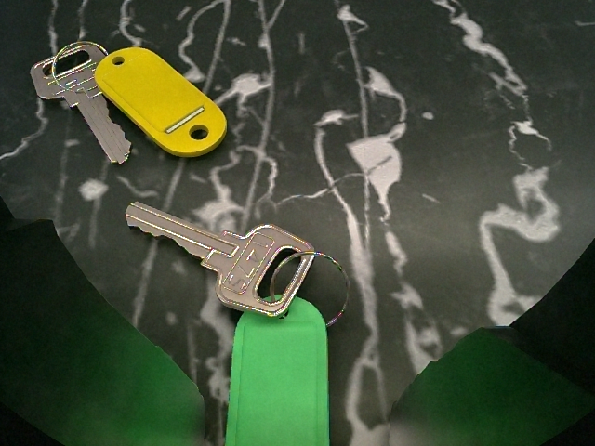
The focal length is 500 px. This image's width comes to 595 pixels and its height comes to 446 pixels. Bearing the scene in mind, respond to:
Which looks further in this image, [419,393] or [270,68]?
[270,68]

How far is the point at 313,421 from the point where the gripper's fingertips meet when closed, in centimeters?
0.9

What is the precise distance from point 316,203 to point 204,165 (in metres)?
0.034

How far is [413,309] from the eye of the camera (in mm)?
121

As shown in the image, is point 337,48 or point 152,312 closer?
point 152,312

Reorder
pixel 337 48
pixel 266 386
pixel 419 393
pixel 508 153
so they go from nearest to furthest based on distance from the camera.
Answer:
pixel 419 393, pixel 266 386, pixel 508 153, pixel 337 48

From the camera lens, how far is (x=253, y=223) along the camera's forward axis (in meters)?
0.134

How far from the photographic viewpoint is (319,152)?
14.5cm

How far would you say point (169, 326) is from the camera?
12.0cm

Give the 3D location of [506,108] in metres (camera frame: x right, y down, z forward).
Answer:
(0.063, -0.035, 0.152)

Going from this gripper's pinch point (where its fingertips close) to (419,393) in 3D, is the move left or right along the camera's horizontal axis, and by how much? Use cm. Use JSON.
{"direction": "right", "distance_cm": 2.0}

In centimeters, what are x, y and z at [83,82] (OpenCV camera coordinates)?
(-6.7, -4.4, 15.8)

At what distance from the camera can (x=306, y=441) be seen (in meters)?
0.102

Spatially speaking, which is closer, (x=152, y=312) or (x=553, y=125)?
(x=152, y=312)

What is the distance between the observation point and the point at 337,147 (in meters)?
0.146

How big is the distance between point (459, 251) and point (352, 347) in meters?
0.038

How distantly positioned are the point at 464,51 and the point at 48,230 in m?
0.155

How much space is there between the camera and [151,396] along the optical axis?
0.070 metres

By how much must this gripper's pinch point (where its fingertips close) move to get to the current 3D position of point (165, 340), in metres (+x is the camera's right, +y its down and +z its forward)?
(-0.031, -0.005, 0.016)

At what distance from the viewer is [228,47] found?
0.168 meters

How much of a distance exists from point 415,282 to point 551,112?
0.237ft

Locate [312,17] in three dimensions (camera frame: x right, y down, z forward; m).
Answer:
(0.005, -0.071, 0.175)

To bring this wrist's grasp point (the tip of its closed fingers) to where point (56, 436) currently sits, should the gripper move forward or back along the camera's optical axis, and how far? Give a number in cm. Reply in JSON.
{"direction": "back", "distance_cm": 5.8}

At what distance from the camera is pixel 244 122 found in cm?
15.2

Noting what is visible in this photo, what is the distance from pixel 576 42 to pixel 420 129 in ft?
0.218

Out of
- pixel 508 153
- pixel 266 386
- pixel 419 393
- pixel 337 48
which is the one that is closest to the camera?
pixel 419 393

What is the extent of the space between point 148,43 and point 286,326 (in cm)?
11.1
